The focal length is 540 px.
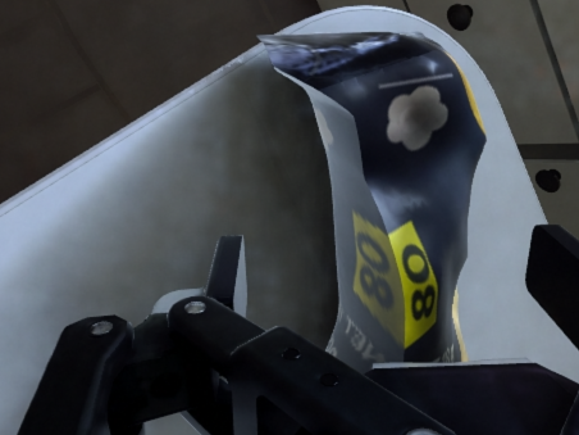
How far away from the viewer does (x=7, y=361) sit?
161mm

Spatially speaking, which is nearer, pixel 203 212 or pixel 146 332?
pixel 146 332

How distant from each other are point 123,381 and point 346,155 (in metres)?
0.080

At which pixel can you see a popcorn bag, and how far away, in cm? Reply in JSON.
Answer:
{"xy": [397, 213], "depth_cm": 13.6}

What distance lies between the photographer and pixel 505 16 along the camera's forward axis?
0.681 metres

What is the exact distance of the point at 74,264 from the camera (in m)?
0.167

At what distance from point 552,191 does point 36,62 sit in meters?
0.786

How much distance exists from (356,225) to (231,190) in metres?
0.052

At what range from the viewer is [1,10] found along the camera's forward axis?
79.3 cm

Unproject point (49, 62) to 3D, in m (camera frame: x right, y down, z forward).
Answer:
(-0.370, -0.239, 0.830)

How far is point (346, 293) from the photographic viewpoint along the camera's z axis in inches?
7.19

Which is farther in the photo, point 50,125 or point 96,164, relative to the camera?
point 50,125

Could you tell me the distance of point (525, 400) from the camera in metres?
0.091

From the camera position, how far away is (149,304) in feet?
0.588

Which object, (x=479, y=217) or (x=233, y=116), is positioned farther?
(x=479, y=217)

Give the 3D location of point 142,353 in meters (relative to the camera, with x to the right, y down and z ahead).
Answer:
(-0.030, 0.028, 0.110)

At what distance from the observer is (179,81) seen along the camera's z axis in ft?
3.045
